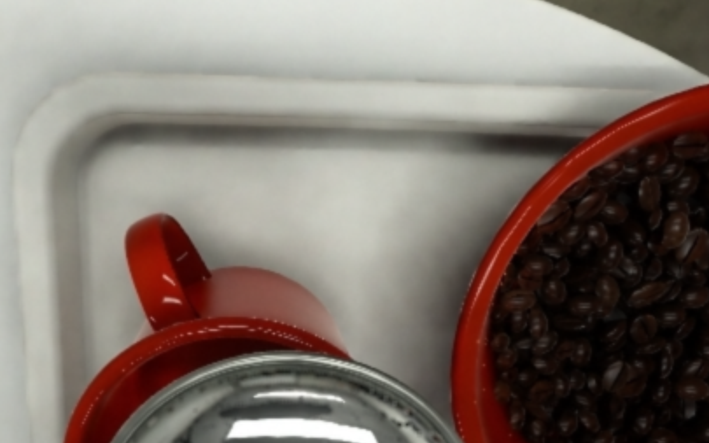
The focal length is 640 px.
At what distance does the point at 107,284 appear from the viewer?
22.4 centimetres

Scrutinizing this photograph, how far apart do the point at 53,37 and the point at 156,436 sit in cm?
15.1

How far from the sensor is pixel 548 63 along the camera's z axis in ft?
0.794

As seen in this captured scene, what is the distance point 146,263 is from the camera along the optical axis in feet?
0.550

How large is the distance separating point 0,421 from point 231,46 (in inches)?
6.73

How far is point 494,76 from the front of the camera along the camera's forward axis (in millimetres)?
240

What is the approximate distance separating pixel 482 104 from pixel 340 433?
0.390 ft

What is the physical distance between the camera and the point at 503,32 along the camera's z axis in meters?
0.238

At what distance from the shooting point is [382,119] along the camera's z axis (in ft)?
0.688

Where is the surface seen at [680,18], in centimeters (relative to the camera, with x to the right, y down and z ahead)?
(45.0, -28.2, 101.4)

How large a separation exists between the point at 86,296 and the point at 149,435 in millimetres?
106

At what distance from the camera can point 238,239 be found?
0.229m

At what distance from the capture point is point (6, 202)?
8.63 inches

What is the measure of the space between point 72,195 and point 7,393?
88 millimetres

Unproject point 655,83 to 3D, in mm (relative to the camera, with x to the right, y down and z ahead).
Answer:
(103, -47, 249)

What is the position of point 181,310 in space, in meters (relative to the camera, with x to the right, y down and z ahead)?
(-0.048, 0.025, 0.168)

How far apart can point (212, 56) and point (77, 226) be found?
0.251 feet

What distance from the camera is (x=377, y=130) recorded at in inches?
8.98
